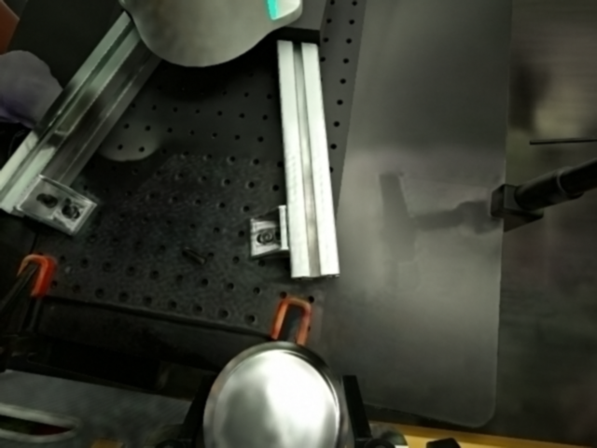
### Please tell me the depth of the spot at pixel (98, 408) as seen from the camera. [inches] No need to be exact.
In camera coordinates, the spot at pixel (98, 408) has a depth of 11 inches.

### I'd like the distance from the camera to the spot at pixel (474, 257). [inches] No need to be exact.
The image puts the spot at pixel (474, 257) at a depth of 12 inches.

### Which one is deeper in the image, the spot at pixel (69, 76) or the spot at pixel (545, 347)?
Seen from the camera, of the spot at pixel (545, 347) and the spot at pixel (69, 76) the further one is the spot at pixel (545, 347).

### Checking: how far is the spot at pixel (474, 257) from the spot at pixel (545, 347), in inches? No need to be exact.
The distance from the spot at pixel (474, 257) to the spot at pixel (545, 347) is 36 inches.

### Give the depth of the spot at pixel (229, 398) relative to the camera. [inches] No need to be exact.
The camera sees the spot at pixel (229, 398) at a depth of 5 inches.

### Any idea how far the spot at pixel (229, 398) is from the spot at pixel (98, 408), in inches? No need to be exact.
The direct distance between the spot at pixel (229, 398) and the spot at pixel (98, 408) works out to 9 inches.

